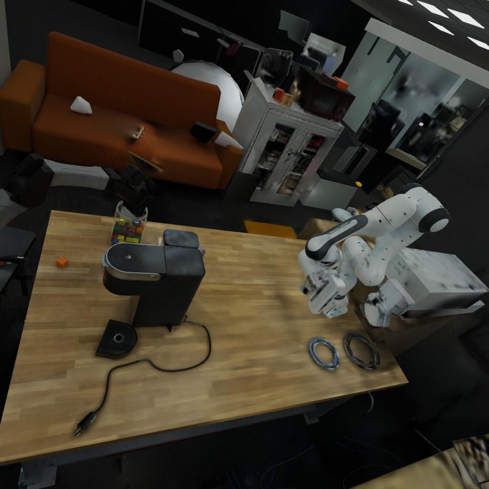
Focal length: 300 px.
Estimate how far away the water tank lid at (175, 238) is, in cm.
104.6
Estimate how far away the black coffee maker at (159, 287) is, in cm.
91.3
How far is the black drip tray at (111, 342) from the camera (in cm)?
93.8
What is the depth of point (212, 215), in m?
2.938
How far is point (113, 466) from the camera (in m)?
1.346
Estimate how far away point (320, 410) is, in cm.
176.7
